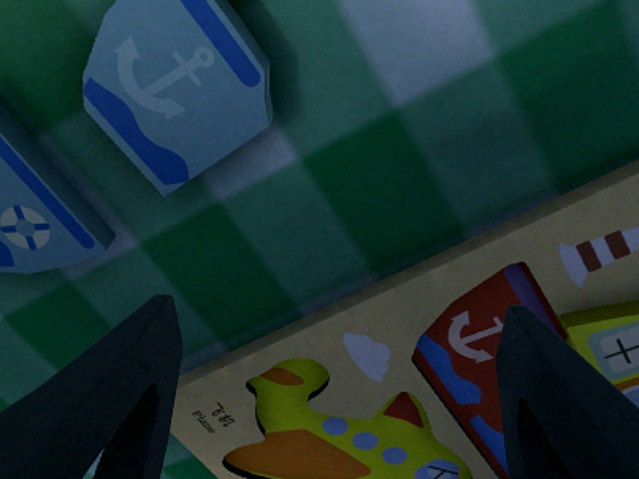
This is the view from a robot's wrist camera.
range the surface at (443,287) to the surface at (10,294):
12 cm
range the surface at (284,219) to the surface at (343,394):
6 cm
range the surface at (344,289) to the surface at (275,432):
6 cm
